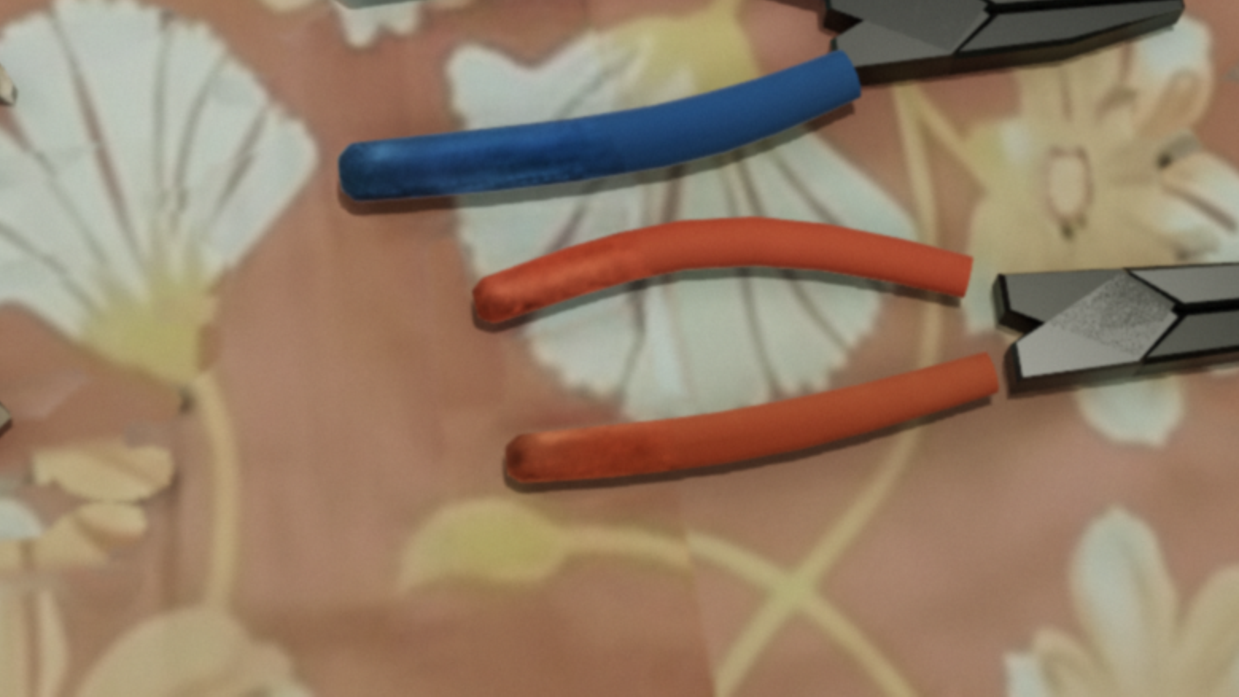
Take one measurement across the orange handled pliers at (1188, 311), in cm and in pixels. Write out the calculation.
Physical size ≈ 1.8 cm
Edge pixels: (1182, 264), (1197, 367)
Size in pixels = √((1197 - 1182)² + (367 - 264)²) = 104 px
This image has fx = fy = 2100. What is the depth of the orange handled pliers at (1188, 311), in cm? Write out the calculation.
Depth = focal length · physical size / size in pixels = 2100 · 1.8 / 104 = 36.3 cm
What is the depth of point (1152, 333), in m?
0.36
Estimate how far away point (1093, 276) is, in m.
0.37
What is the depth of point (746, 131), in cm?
37.6
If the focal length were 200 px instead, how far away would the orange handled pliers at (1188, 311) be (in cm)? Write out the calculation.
Depth = focal length · physical size / size in pixels = 200 · 1.8 / 104 = 3.5 cm
